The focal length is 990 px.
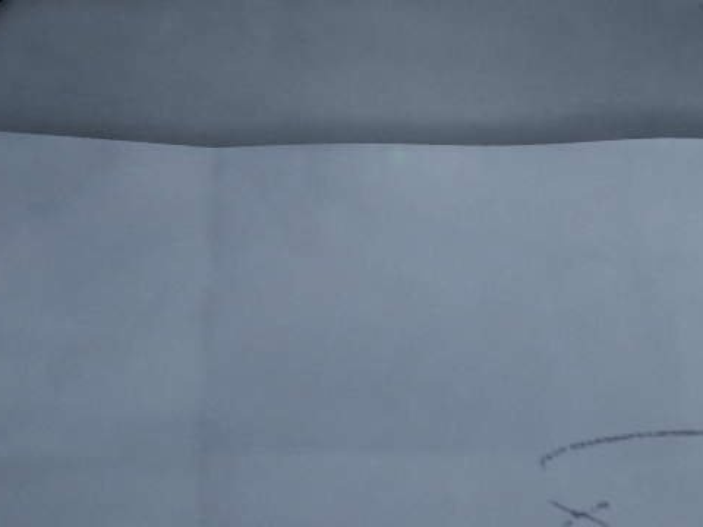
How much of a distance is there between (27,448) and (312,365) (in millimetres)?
45

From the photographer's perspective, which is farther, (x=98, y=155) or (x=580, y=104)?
(x=580, y=104)

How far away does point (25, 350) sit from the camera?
0.494ft

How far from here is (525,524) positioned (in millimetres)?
149

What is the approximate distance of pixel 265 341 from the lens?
15.8cm

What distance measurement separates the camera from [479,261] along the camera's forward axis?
0.526ft

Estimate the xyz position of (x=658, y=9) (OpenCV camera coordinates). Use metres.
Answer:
(0.061, -0.051, 0.197)

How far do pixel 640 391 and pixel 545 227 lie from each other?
3.0 centimetres

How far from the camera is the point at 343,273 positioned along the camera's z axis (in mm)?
160

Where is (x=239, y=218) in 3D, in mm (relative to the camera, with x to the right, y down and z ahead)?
(-18, -7, 163)

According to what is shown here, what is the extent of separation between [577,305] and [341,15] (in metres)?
0.075

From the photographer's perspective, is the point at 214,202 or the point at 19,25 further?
the point at 19,25

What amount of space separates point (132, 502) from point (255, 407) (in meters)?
0.023

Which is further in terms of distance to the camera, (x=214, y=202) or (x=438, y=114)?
(x=438, y=114)

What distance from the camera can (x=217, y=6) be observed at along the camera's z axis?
0.191 meters

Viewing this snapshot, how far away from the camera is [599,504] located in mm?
151

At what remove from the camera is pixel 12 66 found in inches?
7.21

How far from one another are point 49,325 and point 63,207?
1.9 cm

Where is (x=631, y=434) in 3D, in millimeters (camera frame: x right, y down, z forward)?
(44, 26, 153)

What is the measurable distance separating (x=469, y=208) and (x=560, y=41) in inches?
1.97

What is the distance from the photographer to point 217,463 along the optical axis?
152 mm
